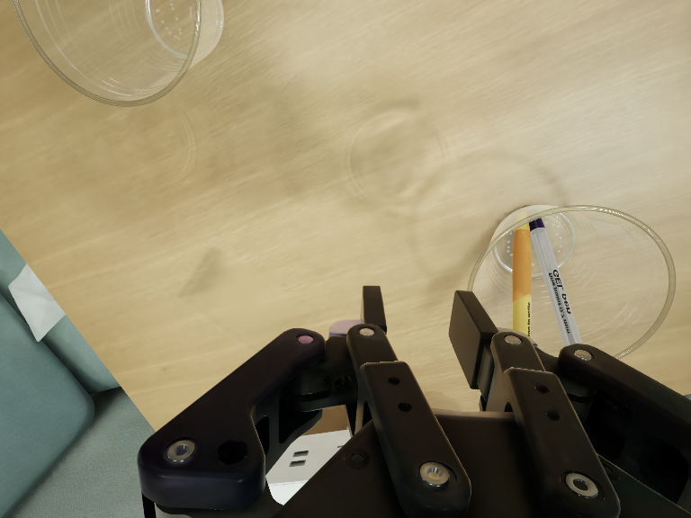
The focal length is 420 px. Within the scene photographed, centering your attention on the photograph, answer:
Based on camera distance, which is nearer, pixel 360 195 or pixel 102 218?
pixel 360 195

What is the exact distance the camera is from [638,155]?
9.62 inches

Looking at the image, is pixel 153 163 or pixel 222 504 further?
pixel 153 163

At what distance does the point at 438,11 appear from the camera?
0.232 meters

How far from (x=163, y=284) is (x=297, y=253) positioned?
12.5cm

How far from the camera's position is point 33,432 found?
746 millimetres

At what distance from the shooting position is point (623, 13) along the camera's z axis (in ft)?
0.715

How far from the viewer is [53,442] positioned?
77.3cm

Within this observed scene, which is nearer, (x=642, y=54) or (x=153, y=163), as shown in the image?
(x=642, y=54)

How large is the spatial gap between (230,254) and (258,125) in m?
0.103

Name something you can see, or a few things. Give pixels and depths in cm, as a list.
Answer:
- yellow pen [522, 308]: 23.4 cm
- purple capped pen [564, 311]: 23.1 cm

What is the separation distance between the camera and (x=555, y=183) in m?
0.259

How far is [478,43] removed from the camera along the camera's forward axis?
0.772 ft

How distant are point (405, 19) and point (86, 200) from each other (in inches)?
10.64

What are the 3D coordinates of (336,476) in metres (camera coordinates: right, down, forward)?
(-0.002, 0.041, 0.079)

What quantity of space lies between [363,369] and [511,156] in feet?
0.672

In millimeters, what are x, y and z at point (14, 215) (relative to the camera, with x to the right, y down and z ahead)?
(-275, -36, 346)

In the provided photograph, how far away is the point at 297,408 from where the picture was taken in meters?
0.122
